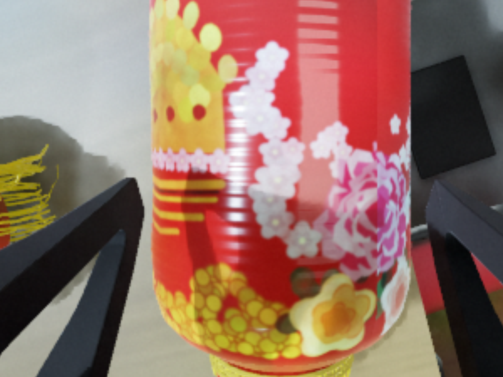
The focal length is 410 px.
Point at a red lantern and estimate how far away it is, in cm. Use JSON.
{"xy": [267, 183], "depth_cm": 12.6}
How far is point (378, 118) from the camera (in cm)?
13.6
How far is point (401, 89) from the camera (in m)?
0.146
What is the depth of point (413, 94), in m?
0.771
